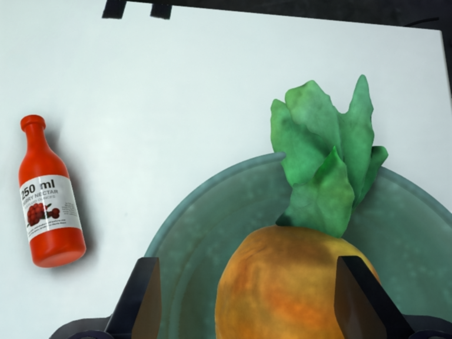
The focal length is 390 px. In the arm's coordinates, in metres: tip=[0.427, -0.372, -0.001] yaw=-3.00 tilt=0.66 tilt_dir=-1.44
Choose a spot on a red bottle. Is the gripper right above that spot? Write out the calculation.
Red bottle: at (40, 163)
Where the gripper would land: (242, 300)
Offset right in the image: about -0.128 m
Offset up in the image: about 0.092 m
Image right, in the arm's axes = (cos(yaw), sin(yaw)) = (cos(-3.00), sin(-3.00)) = (-0.990, -0.141)
Image up, in the arm's axes = (-sin(yaw), cos(yaw)) = (0.141, -0.990)
Move = offset right * image right + offset up * image up = -0.128 * (-0.990, -0.141) + 0.092 * (0.141, -0.990) = (0.140, -0.073) m
Target = tip + move = (0.427, -0.372) + (0.140, -0.073) = (0.567, -0.445) m
Distance to move = sqrt(0.140^2 + (-0.073)^2) = 0.158 m
Lined up (within 0.02 m)? 0.158 >= 0.02, so no
